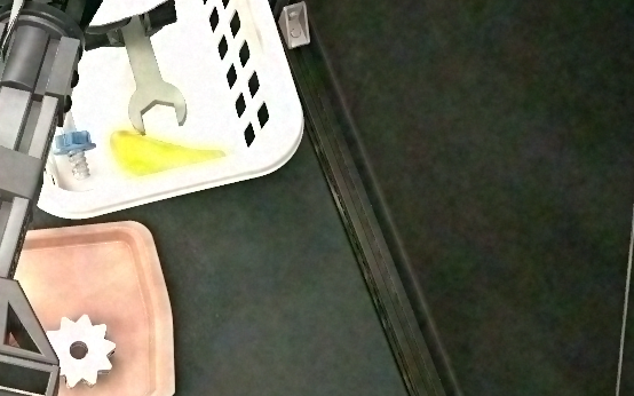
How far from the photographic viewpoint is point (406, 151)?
2.395 ft

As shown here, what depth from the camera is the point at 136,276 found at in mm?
779

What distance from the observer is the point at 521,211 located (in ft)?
1.974

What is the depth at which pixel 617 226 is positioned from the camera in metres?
0.517

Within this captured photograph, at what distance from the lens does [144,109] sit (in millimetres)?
749

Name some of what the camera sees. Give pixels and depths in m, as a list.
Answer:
- pale green toy (147, 77): 0.753 m

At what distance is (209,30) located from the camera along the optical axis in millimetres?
832

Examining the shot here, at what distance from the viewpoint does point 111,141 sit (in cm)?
78.7

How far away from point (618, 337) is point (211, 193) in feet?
1.198

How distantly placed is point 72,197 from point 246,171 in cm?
12.1

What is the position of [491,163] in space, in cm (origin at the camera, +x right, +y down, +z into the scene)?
(9.9, -2.0, 61.8)

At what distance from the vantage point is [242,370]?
77.8 cm

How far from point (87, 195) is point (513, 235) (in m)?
0.272

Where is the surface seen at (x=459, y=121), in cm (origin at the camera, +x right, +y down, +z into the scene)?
(8.4, -4.5, 64.2)
